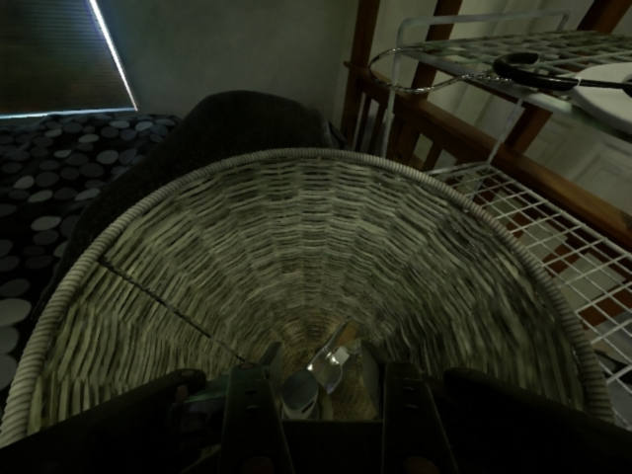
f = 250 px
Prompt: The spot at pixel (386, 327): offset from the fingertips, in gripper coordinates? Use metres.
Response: right 0.089 m / down 0.024 m / forward 0.201 m

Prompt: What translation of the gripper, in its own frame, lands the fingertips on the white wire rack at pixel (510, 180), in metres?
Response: right 0.314 m / up 0.197 m / forward 0.254 m

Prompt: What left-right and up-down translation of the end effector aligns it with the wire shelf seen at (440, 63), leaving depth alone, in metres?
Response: right 0.095 m / up 0.211 m

